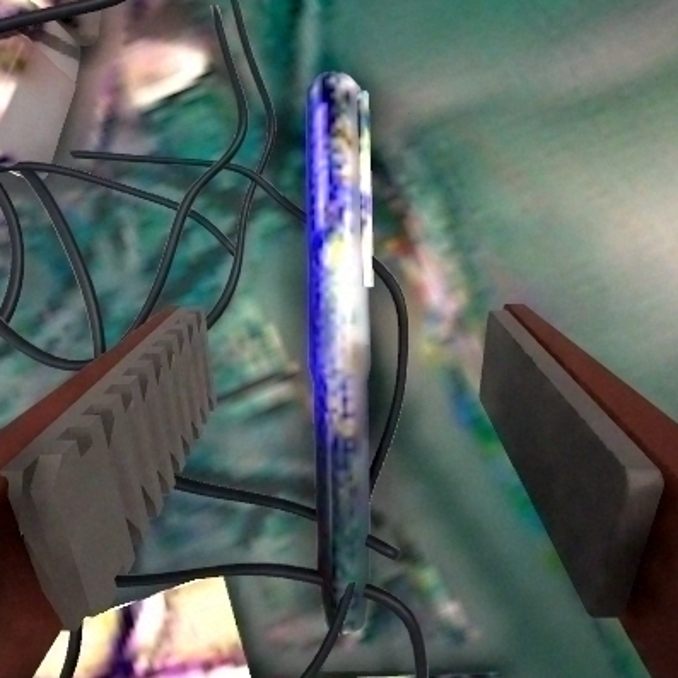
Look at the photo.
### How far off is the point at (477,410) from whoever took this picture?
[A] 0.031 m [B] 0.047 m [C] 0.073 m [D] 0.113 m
D

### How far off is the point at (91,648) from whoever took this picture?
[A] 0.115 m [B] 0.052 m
A

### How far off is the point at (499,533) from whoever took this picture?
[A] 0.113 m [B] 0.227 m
A

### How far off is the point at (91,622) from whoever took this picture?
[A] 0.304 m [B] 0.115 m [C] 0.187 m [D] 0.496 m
B

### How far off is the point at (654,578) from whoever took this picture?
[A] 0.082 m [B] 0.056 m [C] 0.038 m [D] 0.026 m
C

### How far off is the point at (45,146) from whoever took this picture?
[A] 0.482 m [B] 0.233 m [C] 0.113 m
C

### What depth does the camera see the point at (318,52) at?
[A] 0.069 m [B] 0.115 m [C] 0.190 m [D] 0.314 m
B

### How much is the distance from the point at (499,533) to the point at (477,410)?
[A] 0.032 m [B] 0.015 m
A

